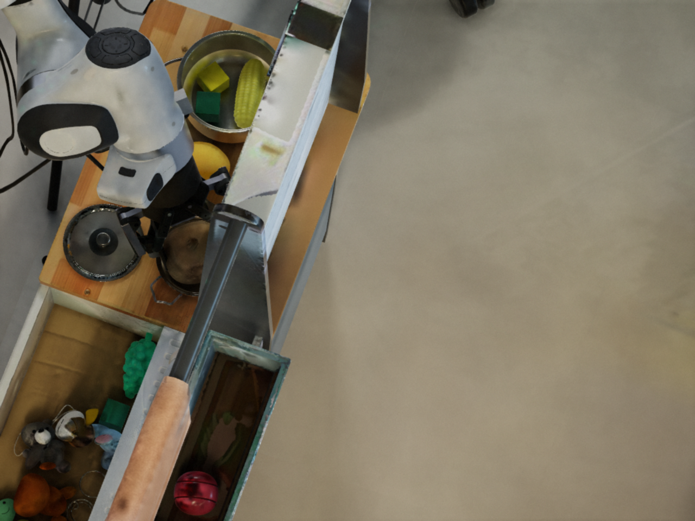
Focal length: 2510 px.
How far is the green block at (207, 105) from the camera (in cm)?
326.3
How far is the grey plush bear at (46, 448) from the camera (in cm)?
301.2
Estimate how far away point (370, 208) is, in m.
3.698
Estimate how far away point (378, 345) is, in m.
3.638
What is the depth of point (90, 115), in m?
2.772
